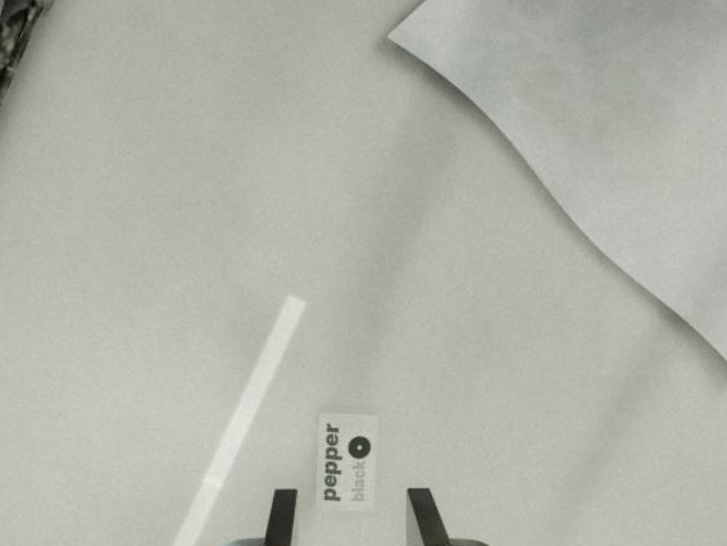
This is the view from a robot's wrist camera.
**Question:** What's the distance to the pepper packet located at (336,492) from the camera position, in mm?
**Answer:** 235 mm

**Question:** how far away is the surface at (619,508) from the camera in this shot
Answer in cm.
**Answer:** 24.3 cm

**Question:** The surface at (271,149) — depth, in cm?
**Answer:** 22.4 cm

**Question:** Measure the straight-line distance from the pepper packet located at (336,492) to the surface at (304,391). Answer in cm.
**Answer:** 4.0 cm

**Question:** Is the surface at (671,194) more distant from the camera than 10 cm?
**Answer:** yes

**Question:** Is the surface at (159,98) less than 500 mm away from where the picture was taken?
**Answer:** yes

